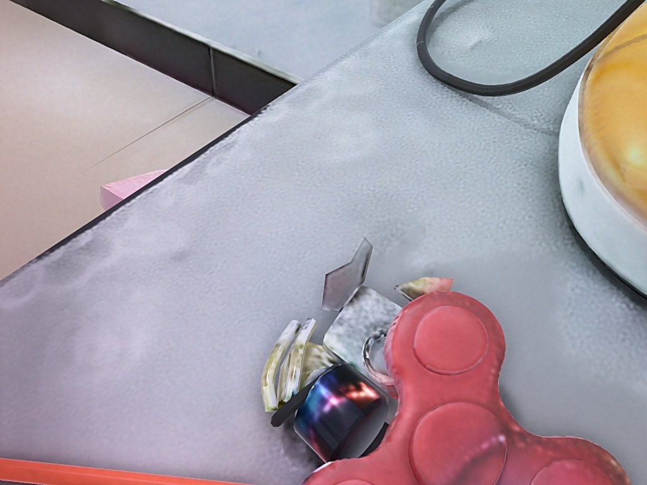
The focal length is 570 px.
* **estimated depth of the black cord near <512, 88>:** 24.9 cm.
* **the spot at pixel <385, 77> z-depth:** 28.3 cm.
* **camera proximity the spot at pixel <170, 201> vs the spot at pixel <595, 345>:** The spot at pixel <595, 345>.
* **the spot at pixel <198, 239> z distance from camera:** 19.9 cm.
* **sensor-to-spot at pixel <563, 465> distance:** 13.0 cm.
